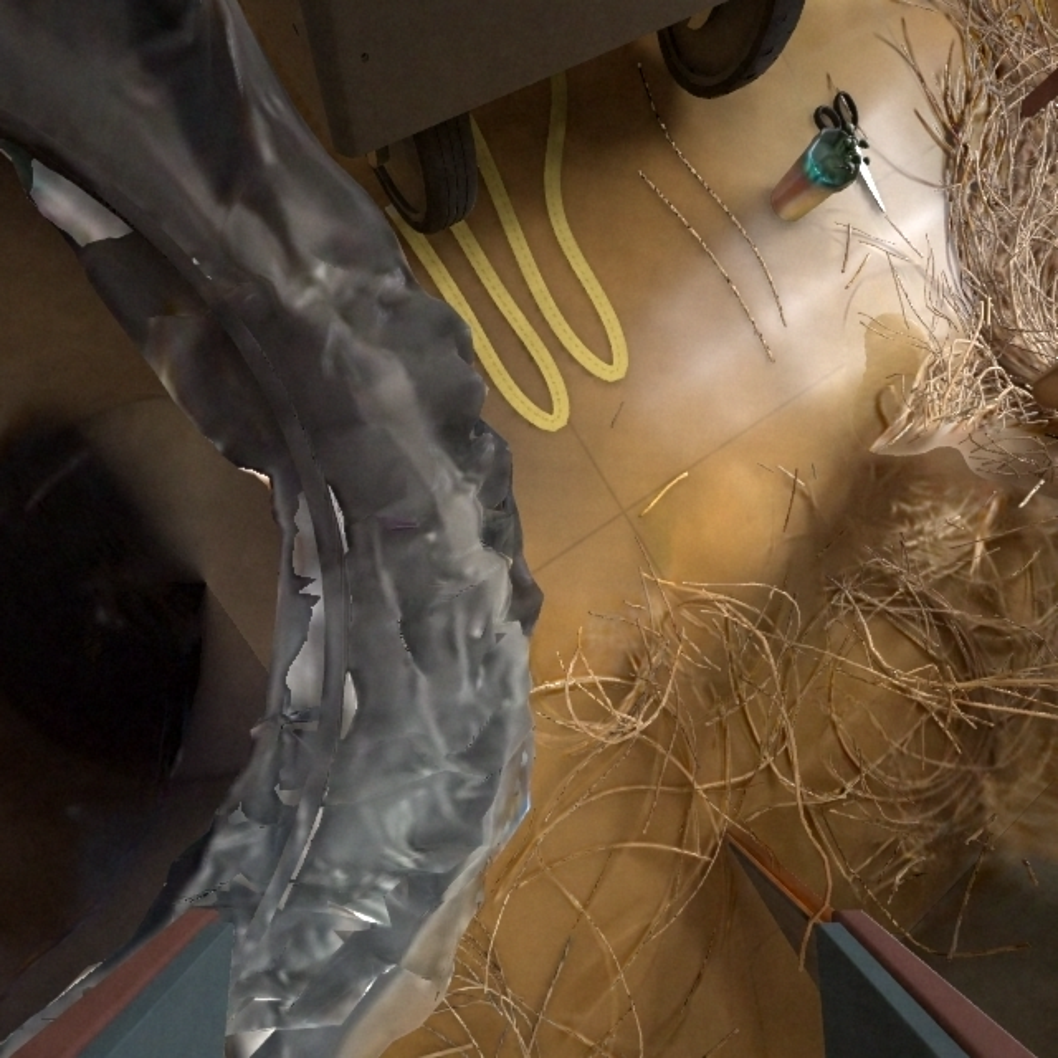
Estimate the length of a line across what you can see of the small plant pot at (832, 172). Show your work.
True size ≈ 5.9 cm
Opposite edges: (800, 155), (837, 193)
Apparent size = √((837 - 800)² + (193 - 155)²) = 53 px
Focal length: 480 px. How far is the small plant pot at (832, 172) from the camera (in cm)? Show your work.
Distance = focal length · true size / apparent size = 480 · 5.9 / 53 = 53.4 cm
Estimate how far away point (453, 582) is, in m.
0.160
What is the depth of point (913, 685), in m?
0.602
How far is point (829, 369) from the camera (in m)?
0.597
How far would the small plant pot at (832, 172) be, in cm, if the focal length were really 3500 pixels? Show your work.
Distance = focal length · true size / apparent size = 3500 · 5.9 / 53 = 389.6 cm
